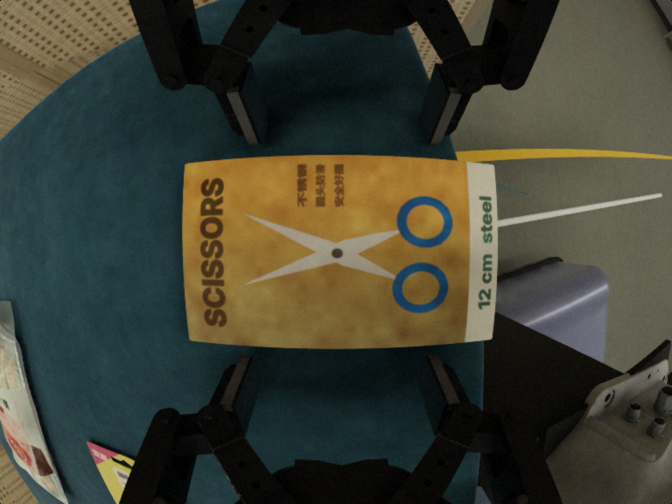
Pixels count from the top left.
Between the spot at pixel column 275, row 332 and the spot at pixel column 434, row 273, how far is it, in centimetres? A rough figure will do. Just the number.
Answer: 8
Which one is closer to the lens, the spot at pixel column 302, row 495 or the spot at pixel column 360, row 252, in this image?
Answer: spot at pixel column 302, row 495
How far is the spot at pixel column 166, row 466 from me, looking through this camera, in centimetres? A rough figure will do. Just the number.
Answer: 7
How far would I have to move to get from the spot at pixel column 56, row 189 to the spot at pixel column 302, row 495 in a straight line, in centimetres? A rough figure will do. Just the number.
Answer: 25
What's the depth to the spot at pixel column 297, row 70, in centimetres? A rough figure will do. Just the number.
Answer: 14
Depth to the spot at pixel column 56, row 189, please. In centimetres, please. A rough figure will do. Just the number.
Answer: 14
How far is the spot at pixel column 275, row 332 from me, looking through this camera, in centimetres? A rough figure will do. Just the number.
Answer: 13
